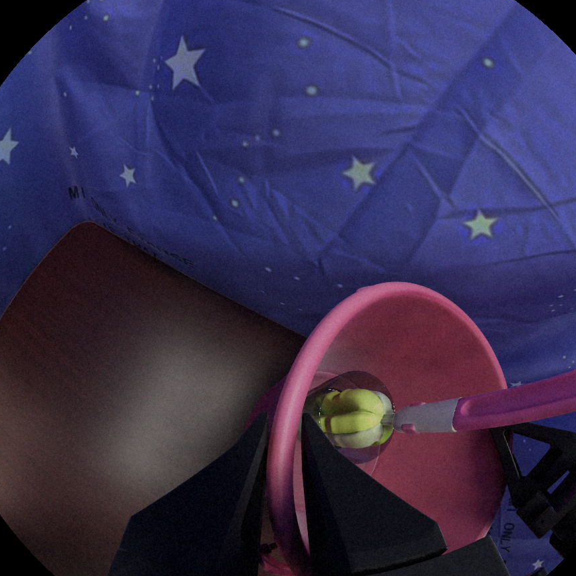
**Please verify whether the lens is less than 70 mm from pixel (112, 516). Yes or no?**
No

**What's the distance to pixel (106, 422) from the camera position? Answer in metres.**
0.221 m

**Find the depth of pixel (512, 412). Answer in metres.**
0.073 m

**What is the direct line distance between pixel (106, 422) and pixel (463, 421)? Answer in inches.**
13.6 in

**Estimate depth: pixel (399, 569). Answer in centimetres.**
1.9 cm

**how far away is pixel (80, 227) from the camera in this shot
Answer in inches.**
12.9 in

